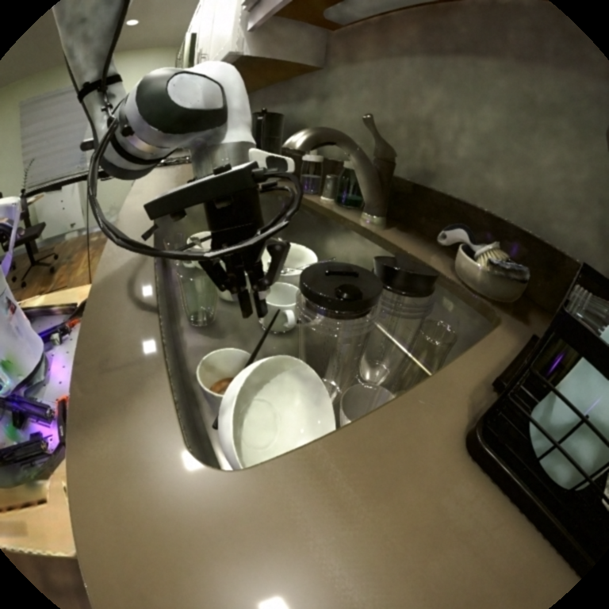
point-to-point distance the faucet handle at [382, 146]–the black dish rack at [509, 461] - 21.1 in
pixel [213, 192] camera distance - 8.9 in
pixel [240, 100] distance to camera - 10.2 in
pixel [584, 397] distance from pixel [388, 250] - 16.4 in
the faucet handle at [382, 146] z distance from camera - 17.9 in
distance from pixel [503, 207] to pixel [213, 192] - 19.0 in
